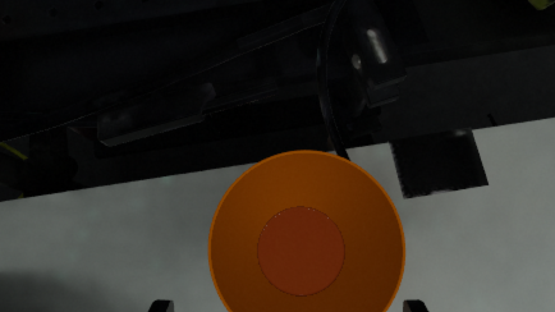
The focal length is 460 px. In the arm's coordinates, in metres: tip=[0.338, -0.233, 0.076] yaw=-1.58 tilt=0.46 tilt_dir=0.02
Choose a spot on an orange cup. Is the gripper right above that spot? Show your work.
Orange cup: at (267, 238)
Going straight down, the gripper lands at: (287, 292)
Gap right in the image: about -0.011 m
Gap up in the image: about 0.029 m
Image right, in the arm's axes = (cos(yaw), sin(yaw)) = (cos(-1.58), sin(-1.58)) = (-0.009, -1.000)
Image up, in the arm's axes = (-sin(yaw), cos(yaw)) = (1.000, -0.009)
Move = gap right * image right + gap up * image up = -0.011 * (-0.009, -1.000) + 0.029 * (1.000, -0.009) = (0.029, 0.011) m
Goal = tip + move = (0.338, -0.233) + (0.029, 0.011) = (0.367, -0.222) m
Length of the move = sqrt(0.029^2 + 0.011^2) = 0.031 m
Lined up (within 0.02 m)? 0.031 >= 0.02, so no
